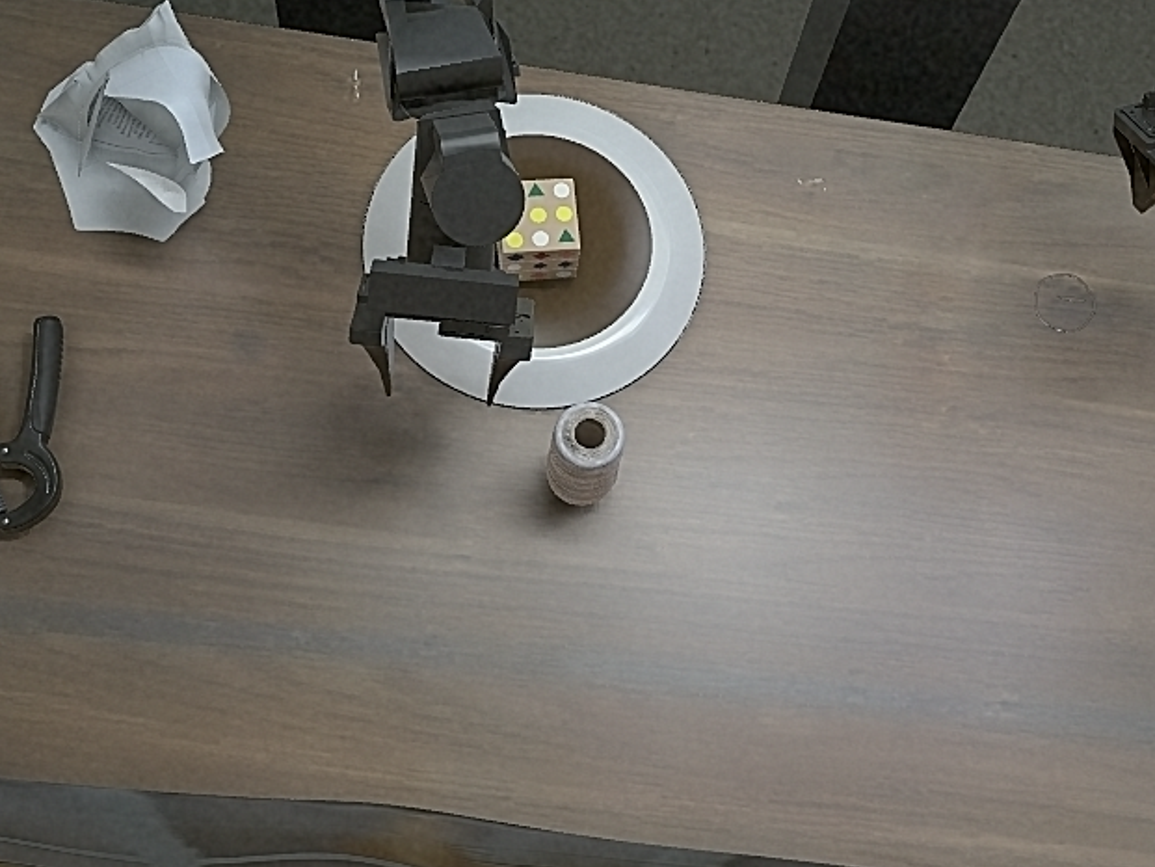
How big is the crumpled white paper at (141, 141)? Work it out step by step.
Actual size ≈ 13.0 cm
Edge pixels: (83, 65), (195, 211)
Size in pixels = √((195 − 83)² + (211 − 65)²) = 184 px
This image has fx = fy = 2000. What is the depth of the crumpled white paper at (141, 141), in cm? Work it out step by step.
Depth = focal length × actual size ÷ size in pixels = 2000 × 13.0 ÷ 184 = 141.3 cm
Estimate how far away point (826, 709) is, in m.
1.447
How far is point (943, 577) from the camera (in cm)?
149.2
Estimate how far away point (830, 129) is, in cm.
159.4
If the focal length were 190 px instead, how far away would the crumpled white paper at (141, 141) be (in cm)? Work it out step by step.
Depth = focal length × actual size ÷ size in pixels = 190 × 13.0 ÷ 184 = 13.4 cm
